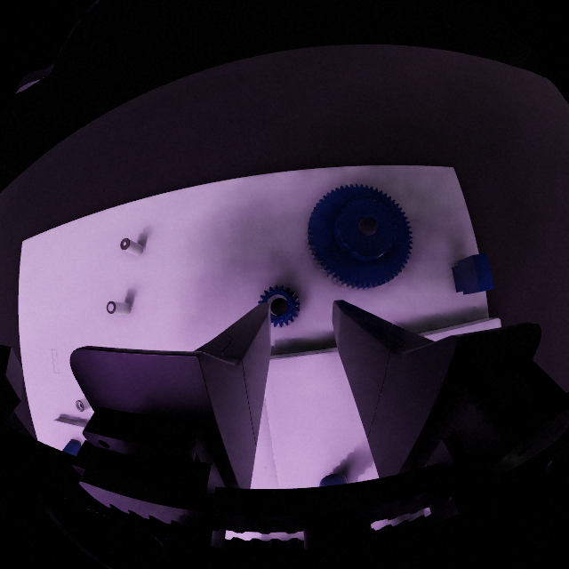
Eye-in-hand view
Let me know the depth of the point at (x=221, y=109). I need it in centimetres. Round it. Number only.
18
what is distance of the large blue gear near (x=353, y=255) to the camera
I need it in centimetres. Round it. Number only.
14
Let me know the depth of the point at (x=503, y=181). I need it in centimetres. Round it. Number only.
16
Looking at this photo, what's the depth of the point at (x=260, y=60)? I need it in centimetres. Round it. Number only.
19
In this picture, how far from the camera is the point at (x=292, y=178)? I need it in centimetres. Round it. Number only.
16
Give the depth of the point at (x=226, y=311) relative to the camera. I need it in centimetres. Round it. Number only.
15
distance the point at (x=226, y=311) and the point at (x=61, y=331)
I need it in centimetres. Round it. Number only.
14
